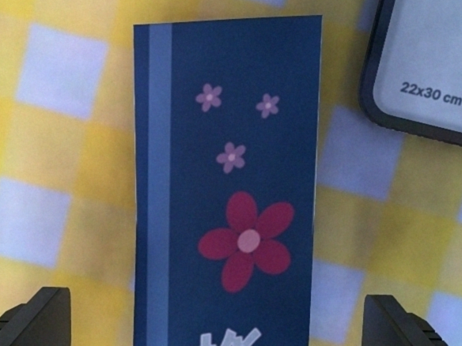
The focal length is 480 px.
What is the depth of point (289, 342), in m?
0.139
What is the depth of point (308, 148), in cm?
13.4
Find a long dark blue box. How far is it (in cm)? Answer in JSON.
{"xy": [190, 124], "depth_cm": 13.3}
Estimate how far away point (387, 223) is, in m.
0.175
